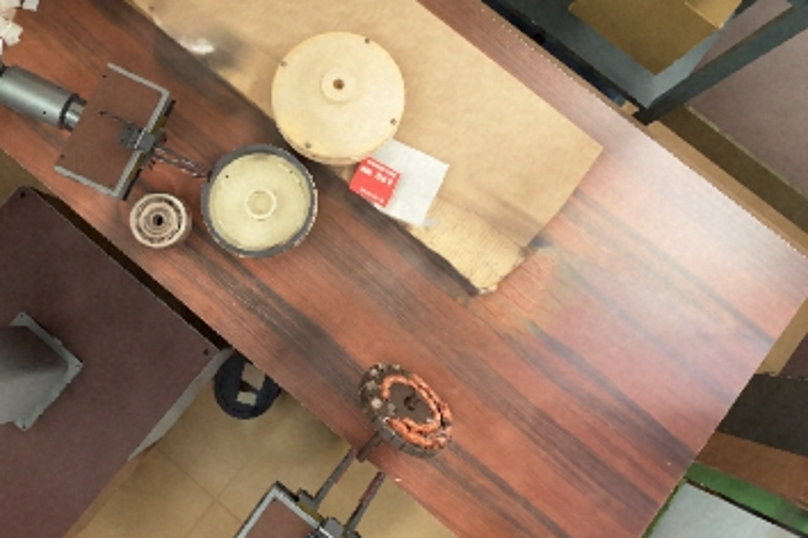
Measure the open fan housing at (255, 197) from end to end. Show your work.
Physical size ≈ 15.4 cm
Opposite edges: (219, 161), (298, 241)
Apparent size = √((298 − 219)² + (241 − 161)²) = 112 px
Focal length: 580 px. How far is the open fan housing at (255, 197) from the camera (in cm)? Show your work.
Distance = focal length × physical size / apparent size = 580 × 15.4 / 112 = 79.8 cm
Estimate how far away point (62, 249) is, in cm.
127.2
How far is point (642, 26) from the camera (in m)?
1.10
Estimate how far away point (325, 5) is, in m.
0.86
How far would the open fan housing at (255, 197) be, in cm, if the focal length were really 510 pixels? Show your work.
Distance = focal length × physical size / apparent size = 510 × 15.4 / 112 = 70.1 cm
